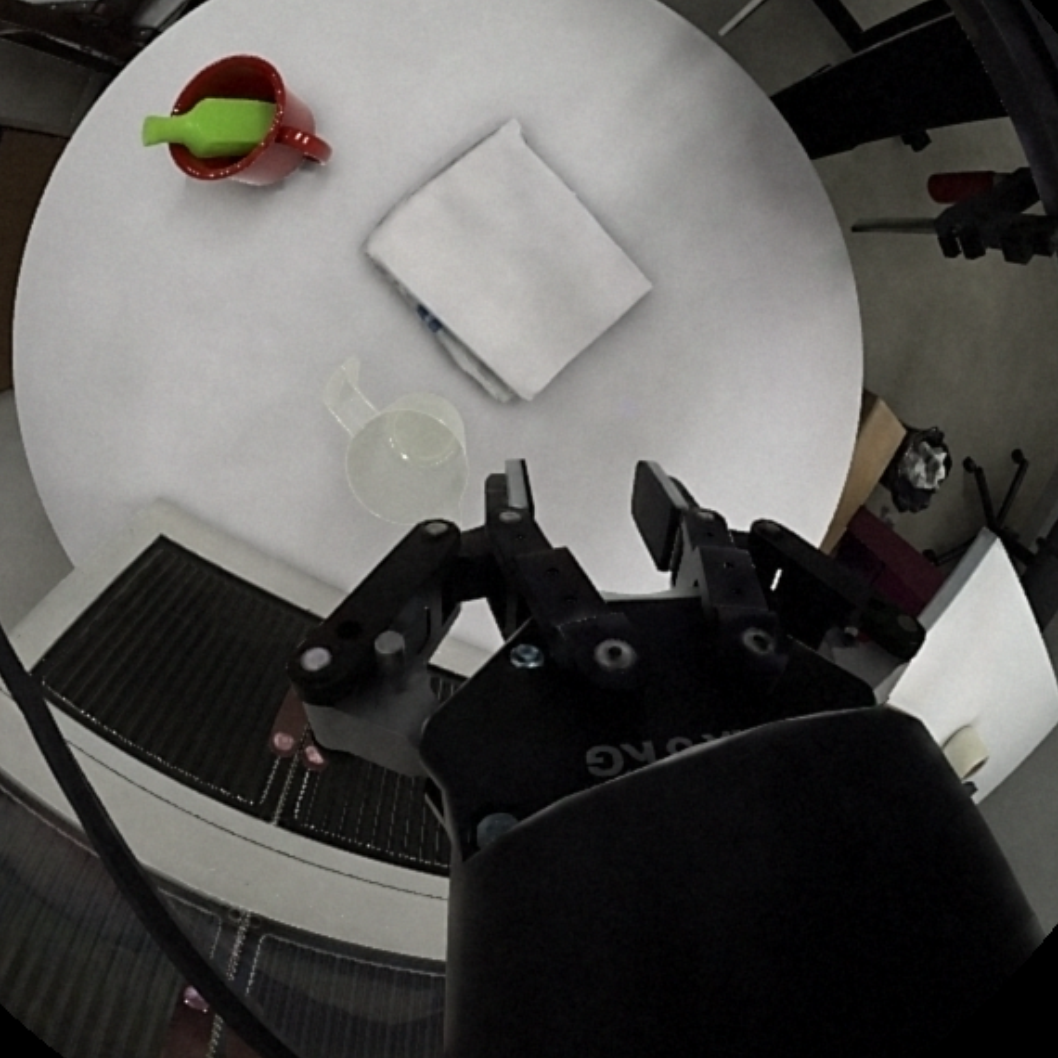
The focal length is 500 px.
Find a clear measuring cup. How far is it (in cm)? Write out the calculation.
Location: (407, 479)
Endpoints: (367, 508), (423, 391)
Apparent span = sqrt((423 - 367)^2 + (508 - 391)^2) = 130 px
Physical span: about 9.4 cm
Depth = focal length * physical span / apparent span = 500 * 9.4 / 130 = 36.2 cm
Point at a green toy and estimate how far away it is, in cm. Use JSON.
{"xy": [229, 125], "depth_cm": 23.9}
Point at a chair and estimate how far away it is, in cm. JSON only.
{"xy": [132, 52], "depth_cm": 44.8}
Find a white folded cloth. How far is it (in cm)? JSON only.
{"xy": [528, 290], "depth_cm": 33.3}
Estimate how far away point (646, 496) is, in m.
0.154
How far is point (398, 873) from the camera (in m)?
0.243
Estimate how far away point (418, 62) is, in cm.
27.8
